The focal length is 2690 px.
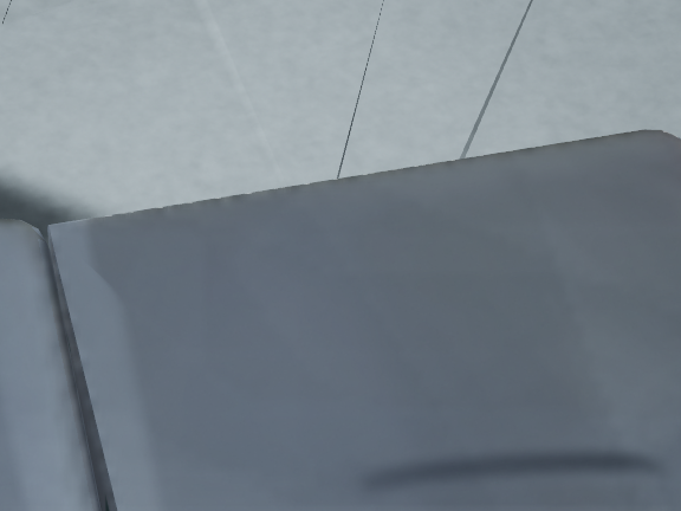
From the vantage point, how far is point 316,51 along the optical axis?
28.53 inches

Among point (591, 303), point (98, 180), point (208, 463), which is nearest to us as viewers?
point (208, 463)

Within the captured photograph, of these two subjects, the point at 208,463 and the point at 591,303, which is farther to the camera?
the point at 591,303

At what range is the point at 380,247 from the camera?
1.762 ft

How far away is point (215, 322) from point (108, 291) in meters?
0.02

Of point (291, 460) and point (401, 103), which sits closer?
point (291, 460)

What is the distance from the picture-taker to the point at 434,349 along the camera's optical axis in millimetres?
519

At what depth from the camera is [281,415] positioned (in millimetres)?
506

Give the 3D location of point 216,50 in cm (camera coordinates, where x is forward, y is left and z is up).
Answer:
(72.5, 3.3, 5.5)

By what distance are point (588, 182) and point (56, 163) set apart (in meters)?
0.18

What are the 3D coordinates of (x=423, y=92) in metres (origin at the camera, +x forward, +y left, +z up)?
(0.715, -0.022, 0.043)

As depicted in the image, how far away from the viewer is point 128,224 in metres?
0.54

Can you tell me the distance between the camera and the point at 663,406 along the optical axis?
0.51 metres

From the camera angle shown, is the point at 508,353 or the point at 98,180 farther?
the point at 98,180

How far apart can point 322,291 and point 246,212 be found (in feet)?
0.09

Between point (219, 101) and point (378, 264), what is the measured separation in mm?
186

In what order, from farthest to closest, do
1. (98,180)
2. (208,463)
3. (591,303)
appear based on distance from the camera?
1. (98,180)
2. (591,303)
3. (208,463)

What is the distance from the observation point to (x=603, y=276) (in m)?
0.53

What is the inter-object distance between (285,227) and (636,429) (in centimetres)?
8.4

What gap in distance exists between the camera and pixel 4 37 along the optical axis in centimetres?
72.5

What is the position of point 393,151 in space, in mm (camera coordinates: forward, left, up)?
(700, -14, 27)

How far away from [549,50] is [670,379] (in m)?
0.23

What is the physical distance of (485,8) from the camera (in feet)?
2.43
